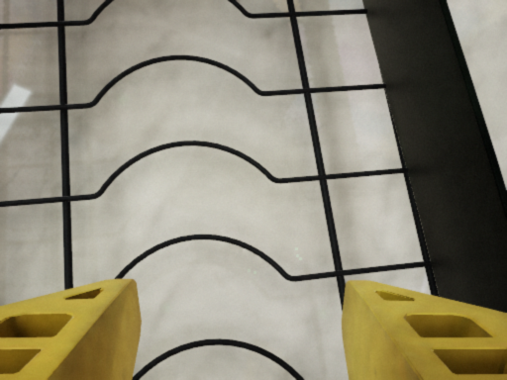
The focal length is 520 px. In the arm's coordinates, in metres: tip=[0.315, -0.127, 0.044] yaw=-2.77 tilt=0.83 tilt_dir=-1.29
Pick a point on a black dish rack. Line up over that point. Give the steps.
Black dish rack: pixel (420, 40)
Going straight down, the gripper lands at: (223, 331)
Error right in the image ≈ 0.062 m
Error up in the image ≈ 0.090 m
Image right, in the arm's axes = (cos(yaw), sin(yaw)) = (cos(-2.77), sin(-2.77)) = (-0.932, -0.363)
Image up, in the arm's axes = (-sin(yaw), cos(yaw)) = (0.363, -0.932)
Move = error right × image right + error up × image up = 0.062 × (-0.932, -0.363) + 0.090 × (0.363, -0.932) = (-0.025, -0.106) m
New position = tip + move = (0.315, -0.127) + (-0.025, -0.106) = (0.290, -0.233) m
Distance to move = √((-0.025)² + (-0.106)²) = 0.109 m
Lined up already (within 0.02 m)? 0.109 ≥ 0.02, so no
